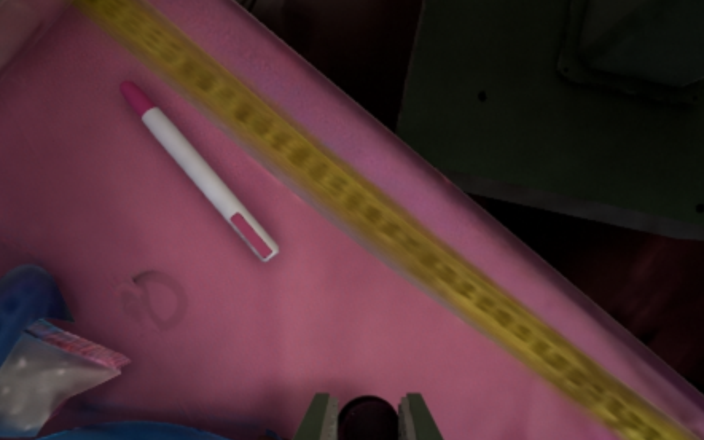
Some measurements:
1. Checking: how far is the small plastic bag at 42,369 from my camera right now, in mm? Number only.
194
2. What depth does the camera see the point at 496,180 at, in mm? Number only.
644
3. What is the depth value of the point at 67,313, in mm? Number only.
219
